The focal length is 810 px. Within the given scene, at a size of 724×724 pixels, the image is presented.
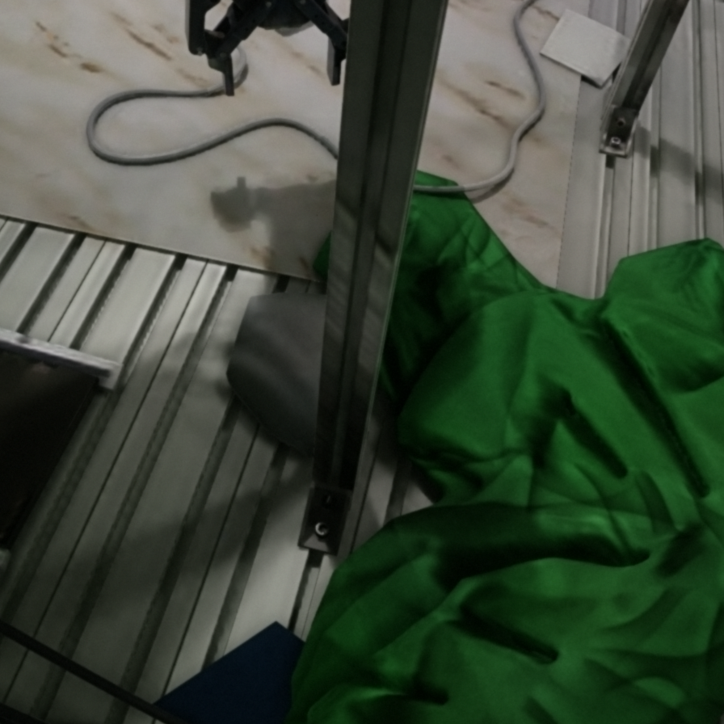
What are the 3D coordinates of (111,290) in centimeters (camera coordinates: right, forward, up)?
(-21.2, 67.8, 6.0)

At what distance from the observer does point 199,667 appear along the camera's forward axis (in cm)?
50.2

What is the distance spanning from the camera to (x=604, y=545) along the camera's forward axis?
53.0cm

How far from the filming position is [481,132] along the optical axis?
2.650 feet

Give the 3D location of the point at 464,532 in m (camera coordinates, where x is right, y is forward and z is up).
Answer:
(0.066, 0.523, -0.110)

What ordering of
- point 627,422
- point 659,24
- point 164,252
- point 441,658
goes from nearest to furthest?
1. point 441,658
2. point 627,422
3. point 164,252
4. point 659,24

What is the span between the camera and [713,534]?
1.741 ft

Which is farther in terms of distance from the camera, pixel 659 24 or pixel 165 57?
pixel 165 57

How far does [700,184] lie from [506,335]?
0.344m

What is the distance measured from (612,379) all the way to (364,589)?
24.3 centimetres

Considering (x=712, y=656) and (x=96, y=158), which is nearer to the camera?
(x=712, y=656)

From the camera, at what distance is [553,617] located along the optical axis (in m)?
0.473

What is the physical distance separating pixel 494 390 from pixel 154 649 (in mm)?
287

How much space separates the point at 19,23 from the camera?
2.772ft

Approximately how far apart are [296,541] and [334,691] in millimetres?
129

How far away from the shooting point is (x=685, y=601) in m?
0.493

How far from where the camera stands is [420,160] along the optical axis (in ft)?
2.549
